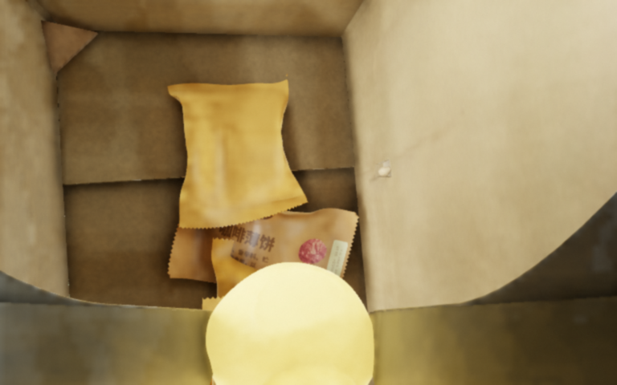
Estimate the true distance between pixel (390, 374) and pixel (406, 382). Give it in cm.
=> roughly 1.2 centimeters
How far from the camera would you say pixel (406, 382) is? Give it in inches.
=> roughly 2.8 inches
